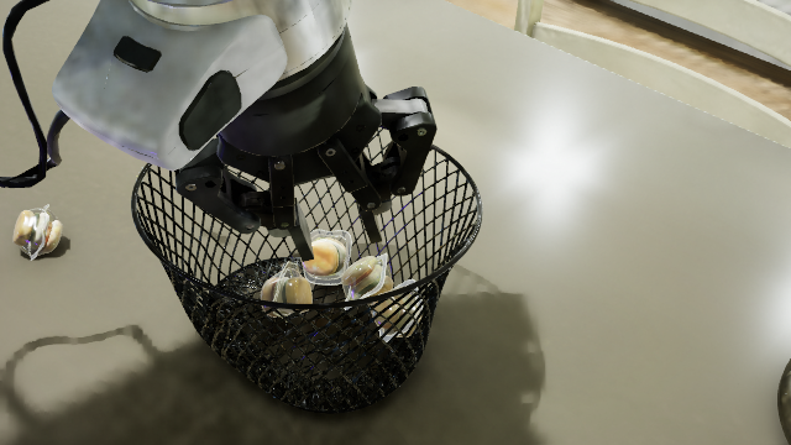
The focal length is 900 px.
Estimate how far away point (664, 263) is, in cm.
64.2
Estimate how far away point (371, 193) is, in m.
0.488
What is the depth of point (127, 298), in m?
0.594
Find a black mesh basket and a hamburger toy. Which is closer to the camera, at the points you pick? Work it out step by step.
Black mesh basket: pixel (183, 284), depth ~ 49.1 cm
Hamburger toy: pixel (42, 225), depth ~ 61.1 cm
Depths: 49.1 < 61.1
Closer to the camera: black mesh basket
